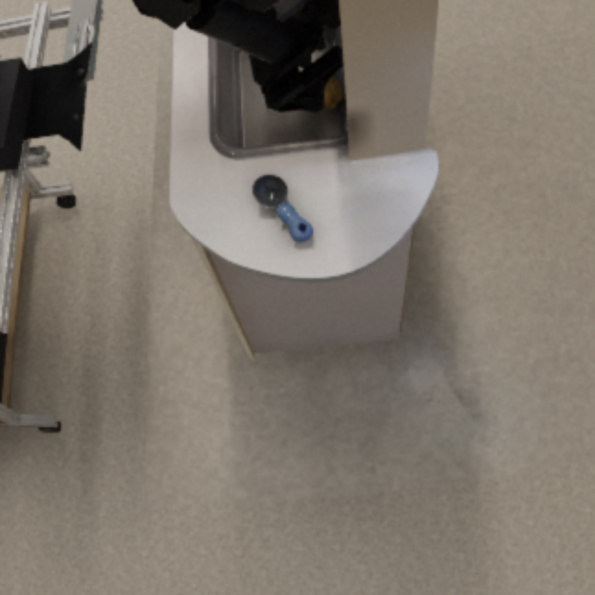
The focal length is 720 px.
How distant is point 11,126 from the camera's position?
0.79 m

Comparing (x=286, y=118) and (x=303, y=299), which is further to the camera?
(x=303, y=299)

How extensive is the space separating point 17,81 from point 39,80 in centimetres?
5.8

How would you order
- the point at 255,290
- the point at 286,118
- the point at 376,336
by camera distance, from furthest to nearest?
the point at 376,336 > the point at 255,290 > the point at 286,118

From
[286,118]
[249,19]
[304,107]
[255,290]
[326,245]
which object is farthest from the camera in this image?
[255,290]

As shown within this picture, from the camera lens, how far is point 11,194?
79.6 centimetres

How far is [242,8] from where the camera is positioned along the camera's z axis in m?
0.63

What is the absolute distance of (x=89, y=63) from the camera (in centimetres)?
85.9

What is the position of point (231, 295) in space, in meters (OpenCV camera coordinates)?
(-0.095, -0.002, 1.031)

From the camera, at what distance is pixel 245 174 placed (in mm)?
746

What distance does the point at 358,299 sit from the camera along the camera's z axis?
42.45 inches

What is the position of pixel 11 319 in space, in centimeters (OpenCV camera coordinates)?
(-52.2, 5.3, 125.4)

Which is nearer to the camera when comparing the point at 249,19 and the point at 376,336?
the point at 249,19

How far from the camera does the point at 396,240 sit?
2.304ft

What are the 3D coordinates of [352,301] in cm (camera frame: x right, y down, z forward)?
(8.3, 0.6, 108.3)

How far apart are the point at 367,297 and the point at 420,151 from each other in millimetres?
370

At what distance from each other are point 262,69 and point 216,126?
0.289 ft

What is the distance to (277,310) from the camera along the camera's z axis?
1.10m

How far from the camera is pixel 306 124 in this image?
2.733ft

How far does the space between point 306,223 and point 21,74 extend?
1.381 feet

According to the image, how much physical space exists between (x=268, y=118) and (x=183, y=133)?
11.9cm

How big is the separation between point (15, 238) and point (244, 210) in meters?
0.28

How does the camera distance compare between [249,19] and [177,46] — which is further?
[177,46]
